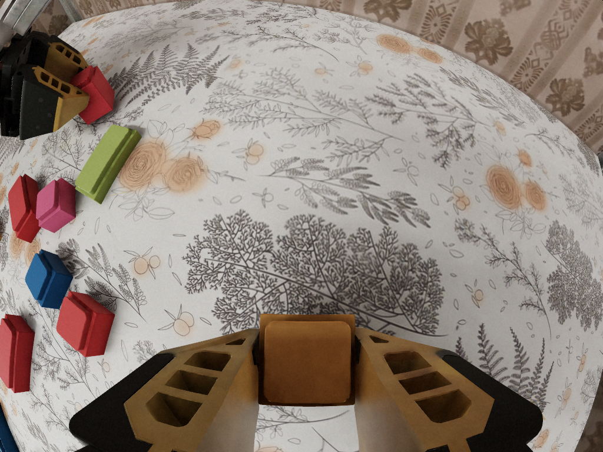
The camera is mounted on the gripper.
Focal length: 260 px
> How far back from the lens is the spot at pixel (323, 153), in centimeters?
16.7 centimeters.
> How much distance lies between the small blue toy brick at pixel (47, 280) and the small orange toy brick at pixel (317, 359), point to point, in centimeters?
18.7 centimeters.
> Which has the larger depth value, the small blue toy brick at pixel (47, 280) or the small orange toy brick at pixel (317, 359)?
The small blue toy brick.
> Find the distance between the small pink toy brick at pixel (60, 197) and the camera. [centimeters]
13.9 centimeters.
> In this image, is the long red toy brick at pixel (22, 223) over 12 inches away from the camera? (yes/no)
No.
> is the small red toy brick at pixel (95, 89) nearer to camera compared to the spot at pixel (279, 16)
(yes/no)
Yes.
